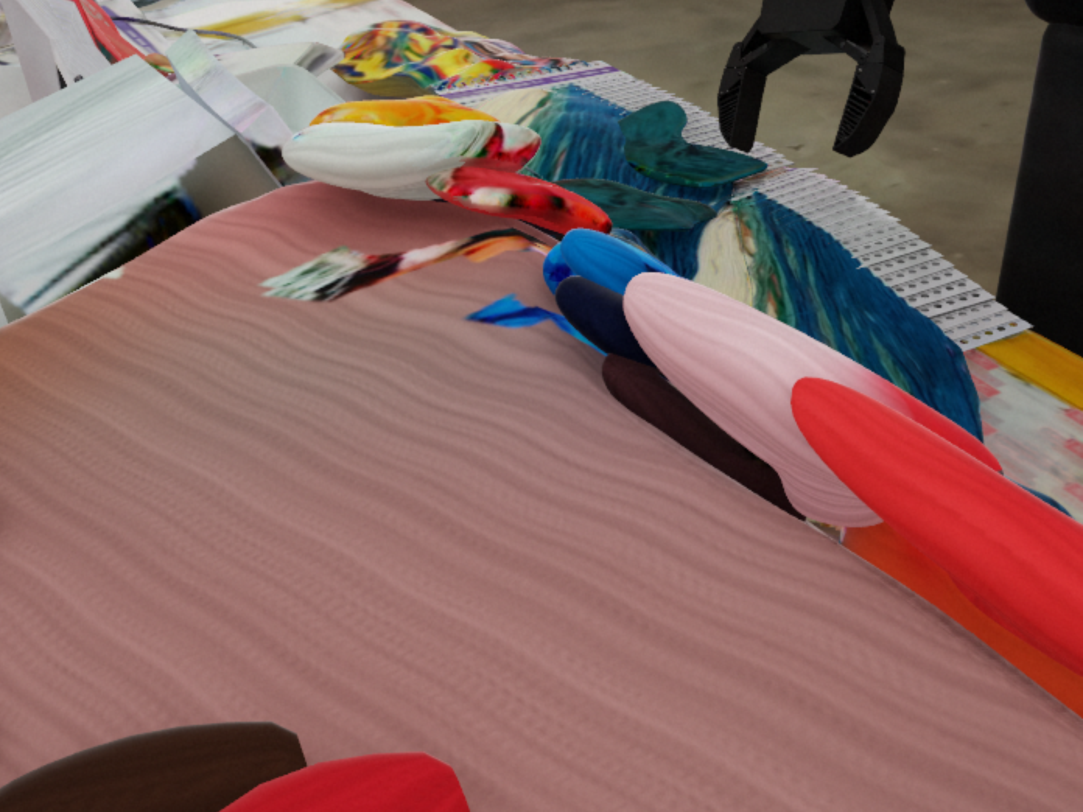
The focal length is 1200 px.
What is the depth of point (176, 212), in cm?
103.5
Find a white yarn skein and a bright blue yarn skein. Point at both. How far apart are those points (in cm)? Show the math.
White yarn skein: pixel (339, 150), depth ~ 82.5 cm
Bright blue yarn skein: pixel (582, 254), depth ~ 70.9 cm
Difference across the image ~ 18.4 cm
Depth difference = 82.5 - 70.9 = 11.6 cm
Straight-line distance = sqrt(difference across the image**2 + depth difference**2) = sqrt(18.4**2 + 11.6**2) = 21.8 cm
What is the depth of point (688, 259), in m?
1.130
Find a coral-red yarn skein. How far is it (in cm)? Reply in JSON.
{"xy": [999, 539], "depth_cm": 48.9}
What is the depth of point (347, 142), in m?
0.826
